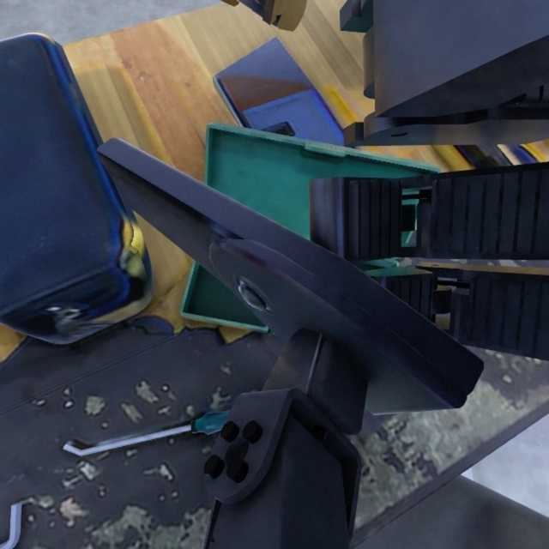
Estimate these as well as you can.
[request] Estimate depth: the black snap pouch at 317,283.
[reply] 0.072 meters.
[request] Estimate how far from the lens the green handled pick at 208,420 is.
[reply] 0.191 meters.
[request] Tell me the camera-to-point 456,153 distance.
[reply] 0.263 meters.
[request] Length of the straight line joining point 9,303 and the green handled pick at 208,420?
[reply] 0.128 meters.
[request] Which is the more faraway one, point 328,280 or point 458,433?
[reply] Point 458,433.
